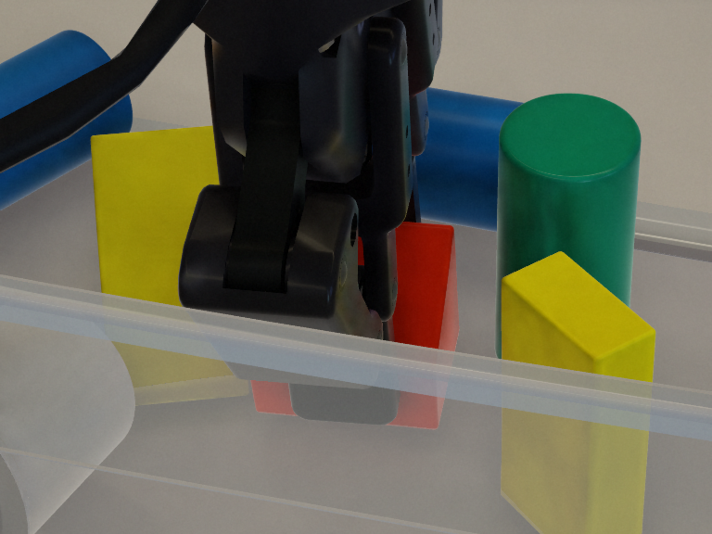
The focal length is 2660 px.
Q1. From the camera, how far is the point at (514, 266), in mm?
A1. 548mm

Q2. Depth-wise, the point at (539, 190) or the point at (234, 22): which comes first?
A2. the point at (234, 22)

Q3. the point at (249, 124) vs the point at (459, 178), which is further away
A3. the point at (459, 178)

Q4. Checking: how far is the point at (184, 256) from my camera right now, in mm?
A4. 449mm

